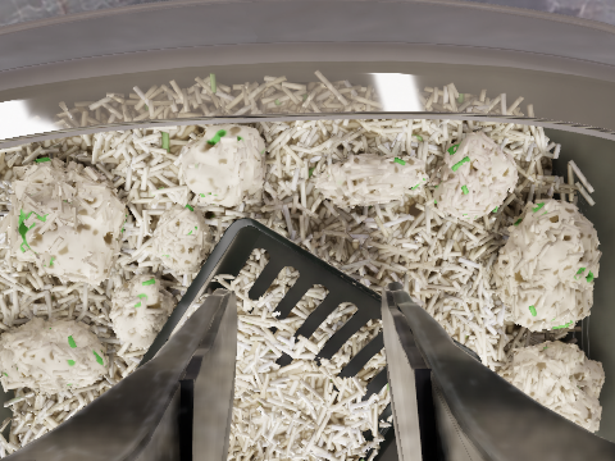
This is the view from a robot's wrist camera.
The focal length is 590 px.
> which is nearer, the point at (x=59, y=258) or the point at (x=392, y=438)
the point at (x=59, y=258)
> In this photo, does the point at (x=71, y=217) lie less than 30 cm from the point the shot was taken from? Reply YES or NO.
YES
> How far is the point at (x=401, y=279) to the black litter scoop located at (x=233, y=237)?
6.8 cm
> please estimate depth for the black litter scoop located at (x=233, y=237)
18.8 cm
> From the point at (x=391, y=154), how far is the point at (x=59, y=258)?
11.3 cm
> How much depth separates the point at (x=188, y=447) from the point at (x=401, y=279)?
12.7 cm
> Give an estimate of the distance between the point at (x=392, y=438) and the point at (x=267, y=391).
5.2 cm
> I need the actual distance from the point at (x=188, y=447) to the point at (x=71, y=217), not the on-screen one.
12.2 cm
